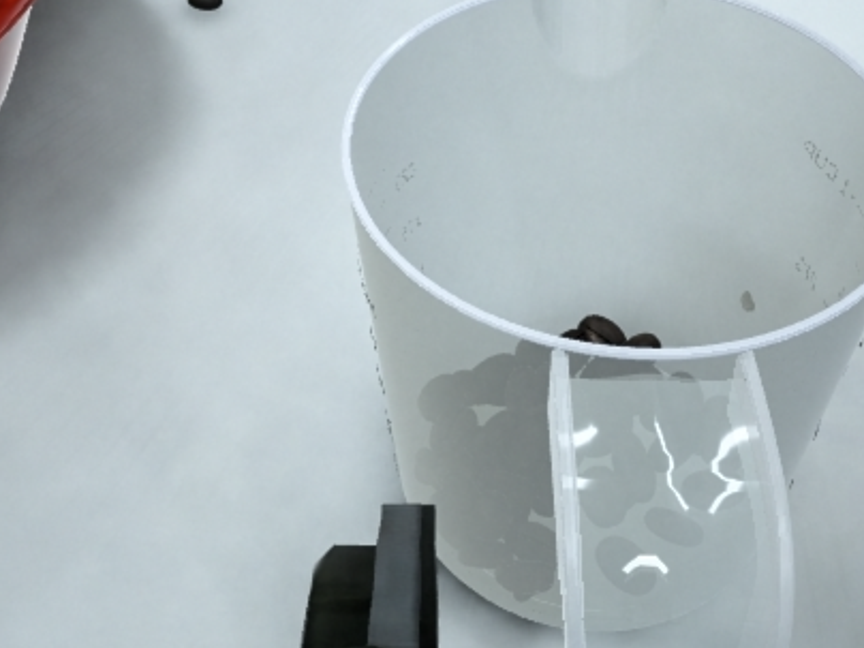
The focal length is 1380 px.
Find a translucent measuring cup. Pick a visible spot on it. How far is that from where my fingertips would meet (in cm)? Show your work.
Where the fingertips would meet: at (656, 567), depth ≈ 16.6 cm
Translucent measuring cup: at (492, 251), depth ≈ 26.1 cm
Forward = object depth - fingertip depth = 26.1 - 16.6 = 9.5 cm
Right of the fingertips ≈ -1.0 cm
Down from the fingertips ≈ -3.5 cm
Total distance = sqrt(forward^2 + right^2 + down^2) = sqrt(9.5^2 + (-1.0)^2 + (-3.5)^2) = 10.2 cm
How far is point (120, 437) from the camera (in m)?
0.27
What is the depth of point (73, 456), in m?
0.27
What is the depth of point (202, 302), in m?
0.29
